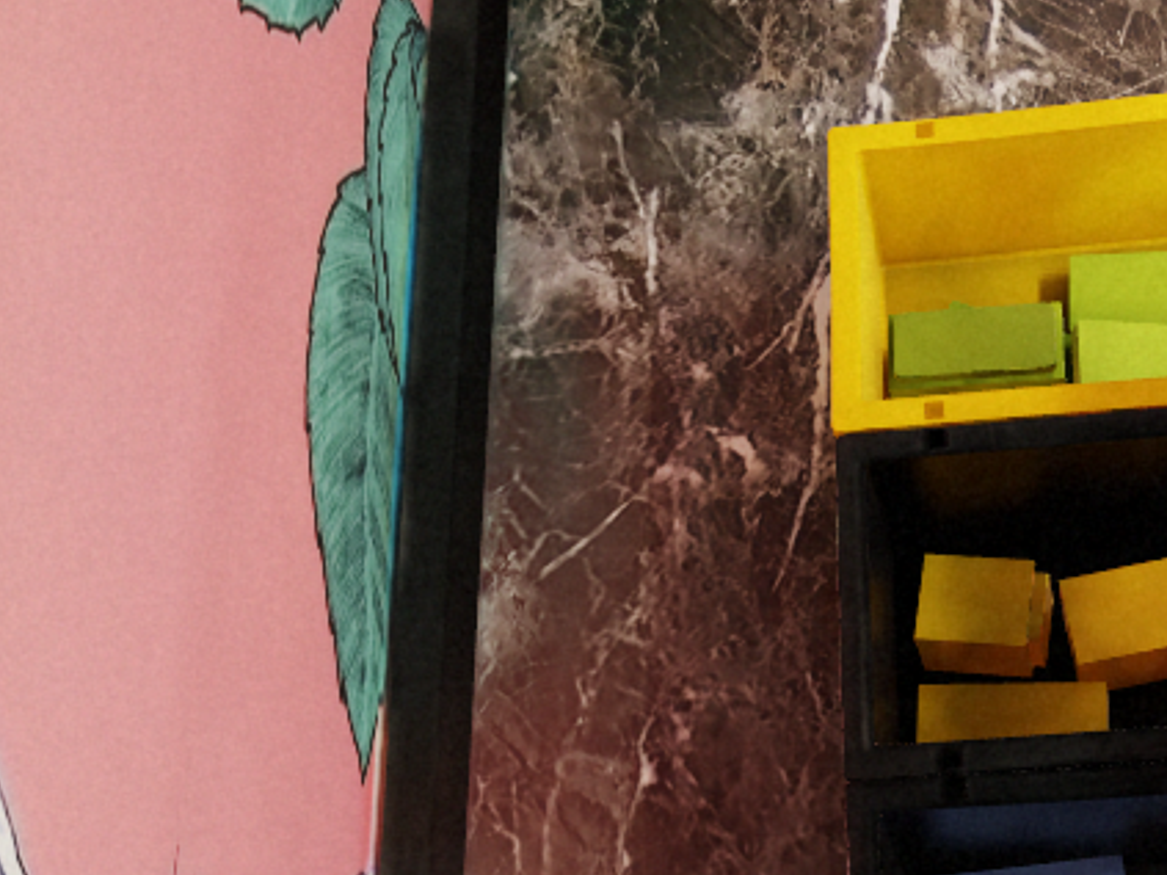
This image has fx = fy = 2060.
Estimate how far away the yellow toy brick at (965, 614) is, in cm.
72.8
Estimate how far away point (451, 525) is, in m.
0.802
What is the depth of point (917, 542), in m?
0.739
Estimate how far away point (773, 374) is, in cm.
78.4
